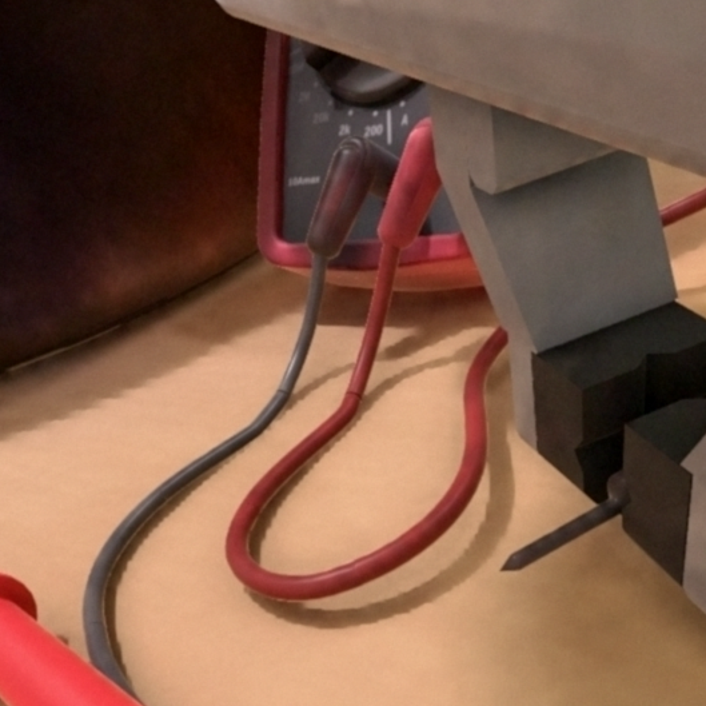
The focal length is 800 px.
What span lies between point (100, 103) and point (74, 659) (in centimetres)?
15.2

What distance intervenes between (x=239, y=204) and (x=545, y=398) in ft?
0.564

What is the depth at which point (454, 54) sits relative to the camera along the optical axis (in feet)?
0.220

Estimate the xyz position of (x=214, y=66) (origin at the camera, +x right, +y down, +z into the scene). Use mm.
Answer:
(-38, -75, 228)

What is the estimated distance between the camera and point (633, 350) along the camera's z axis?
8.7 centimetres

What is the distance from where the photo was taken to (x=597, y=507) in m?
0.085

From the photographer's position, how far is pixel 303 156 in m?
0.199

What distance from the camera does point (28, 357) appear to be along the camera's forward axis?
8.91 inches

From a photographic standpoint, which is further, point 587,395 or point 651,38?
point 587,395

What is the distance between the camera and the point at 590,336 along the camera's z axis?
91 mm

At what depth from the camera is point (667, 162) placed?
0.162 ft

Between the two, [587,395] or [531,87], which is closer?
[531,87]

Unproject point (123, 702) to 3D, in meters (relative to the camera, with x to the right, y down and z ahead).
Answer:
(-0.026, 0.039, 0.084)

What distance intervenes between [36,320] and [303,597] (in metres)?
0.146

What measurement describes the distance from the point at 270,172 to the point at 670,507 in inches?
5.78

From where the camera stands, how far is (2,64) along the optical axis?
0.191 metres

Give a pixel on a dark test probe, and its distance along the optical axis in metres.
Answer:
(519, 561), 0.082 metres
